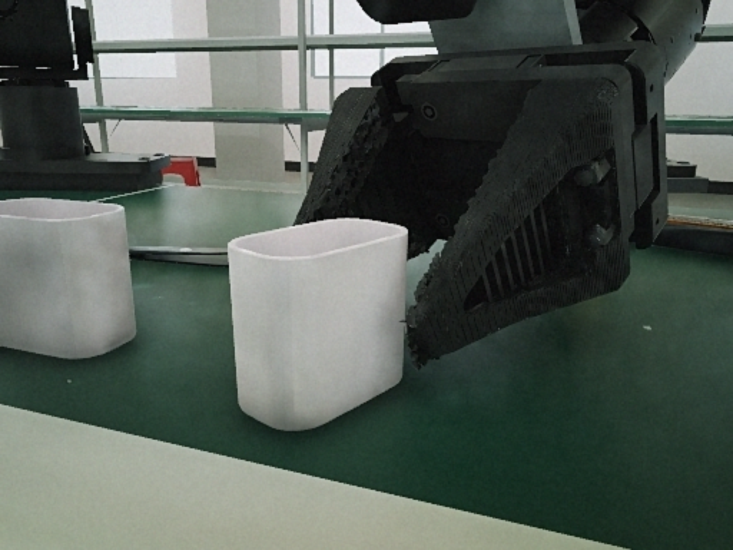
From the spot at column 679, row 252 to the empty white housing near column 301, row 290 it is 25.7 cm.
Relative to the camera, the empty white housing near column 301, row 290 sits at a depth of 13.1 cm.
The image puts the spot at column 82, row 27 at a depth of 47.5 cm.
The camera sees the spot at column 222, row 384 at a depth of 16.5 cm.
